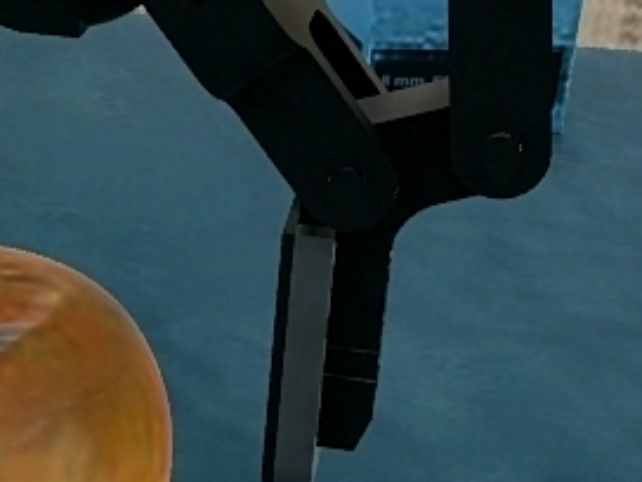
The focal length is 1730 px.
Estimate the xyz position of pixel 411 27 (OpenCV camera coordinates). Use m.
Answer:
(0.026, -0.061, 0.498)

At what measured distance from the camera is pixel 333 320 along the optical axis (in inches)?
8.84

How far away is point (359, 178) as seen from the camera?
21.1 centimetres

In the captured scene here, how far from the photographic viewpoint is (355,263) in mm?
221

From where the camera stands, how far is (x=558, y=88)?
518mm

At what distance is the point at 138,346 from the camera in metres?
0.25

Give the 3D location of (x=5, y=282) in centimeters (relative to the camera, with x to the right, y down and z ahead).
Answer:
(-4.5, 0.6, 24.5)

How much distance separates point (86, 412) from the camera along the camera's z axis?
23.1 cm

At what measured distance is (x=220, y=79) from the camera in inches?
8.07

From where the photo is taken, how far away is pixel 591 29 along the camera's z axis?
0.96 metres

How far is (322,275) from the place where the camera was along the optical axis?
0.716 feet
